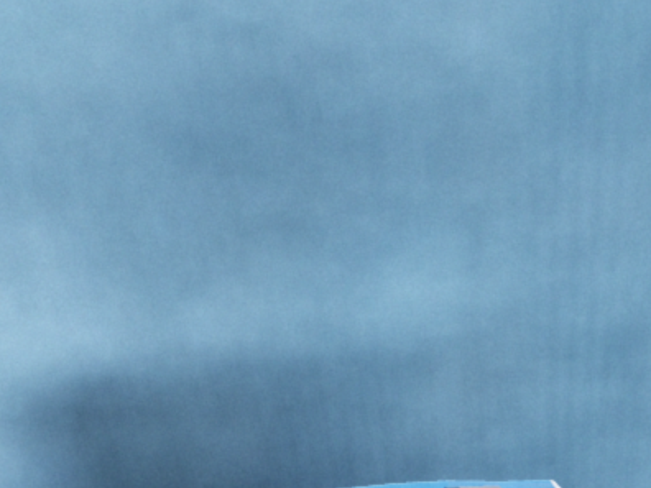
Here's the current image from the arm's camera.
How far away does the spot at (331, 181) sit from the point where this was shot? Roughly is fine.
approximately 21 centimetres

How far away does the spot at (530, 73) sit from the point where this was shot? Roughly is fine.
approximately 21 centimetres

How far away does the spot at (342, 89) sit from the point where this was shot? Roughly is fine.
approximately 20 centimetres

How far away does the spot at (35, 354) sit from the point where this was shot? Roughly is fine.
approximately 21 centimetres

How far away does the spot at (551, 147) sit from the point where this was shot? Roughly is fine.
approximately 21 centimetres

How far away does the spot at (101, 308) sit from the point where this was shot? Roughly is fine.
approximately 21 centimetres

